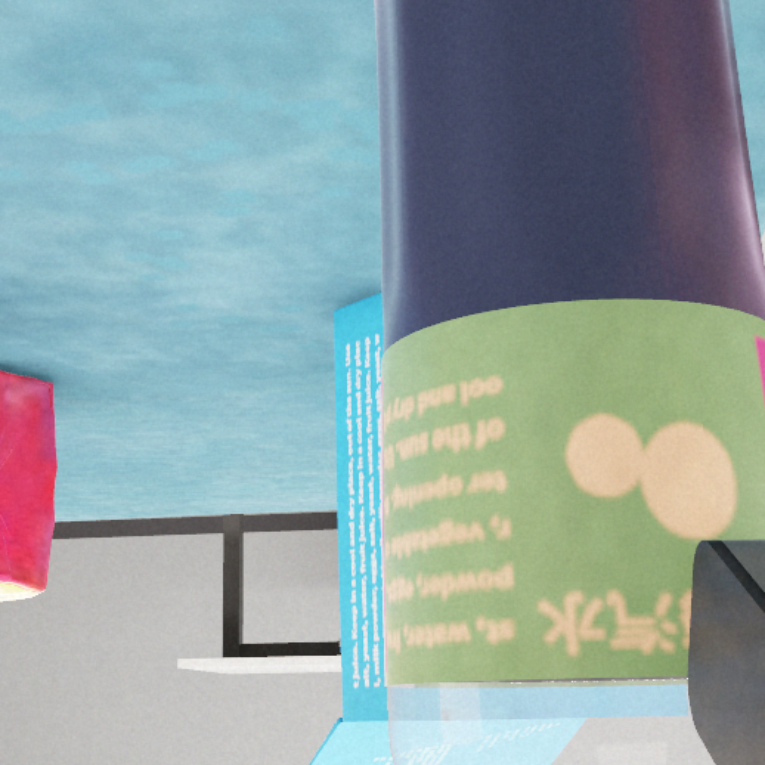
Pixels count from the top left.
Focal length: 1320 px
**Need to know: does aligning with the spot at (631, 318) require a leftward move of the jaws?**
No

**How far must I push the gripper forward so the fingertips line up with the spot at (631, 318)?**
3.2 cm

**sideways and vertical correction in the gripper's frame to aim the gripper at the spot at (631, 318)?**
Right by 4.4 cm; up by 2.6 cm

